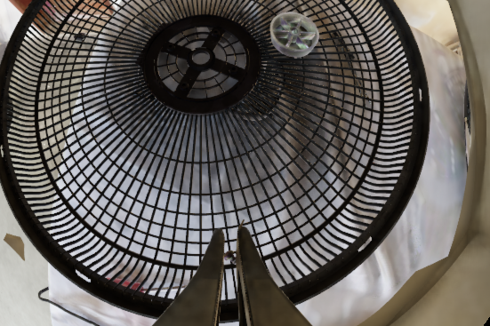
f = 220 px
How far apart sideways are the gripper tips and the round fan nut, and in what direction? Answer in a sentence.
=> I'd say 64 mm to the right.
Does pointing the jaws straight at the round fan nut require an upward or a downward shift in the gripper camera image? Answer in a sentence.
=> Move the hand up.
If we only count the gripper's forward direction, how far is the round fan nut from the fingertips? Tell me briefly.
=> Around 173 mm forward.
